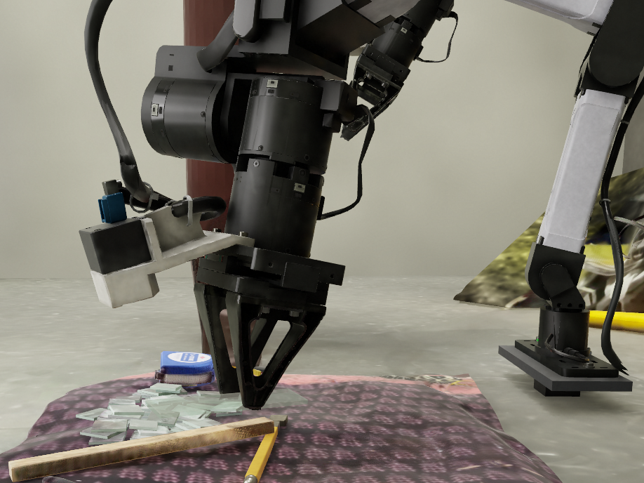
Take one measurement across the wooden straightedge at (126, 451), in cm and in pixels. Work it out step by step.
True size ≈ 21.2 cm
Edge pixels: (9, 472), (274, 425)
Size in the image = √((274 - 9)² + (472 - 425)²) = 269 px
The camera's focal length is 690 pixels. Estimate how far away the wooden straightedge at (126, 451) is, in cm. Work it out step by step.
Distance = focal length · true size / size in the image = 690 · 21.2 / 269 = 54.4 cm
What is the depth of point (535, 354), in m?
0.92
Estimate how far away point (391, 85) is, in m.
0.84
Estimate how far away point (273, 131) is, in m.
0.42
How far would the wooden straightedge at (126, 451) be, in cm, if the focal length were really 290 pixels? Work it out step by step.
Distance = focal length · true size / size in the image = 290 · 21.2 / 269 = 22.9 cm
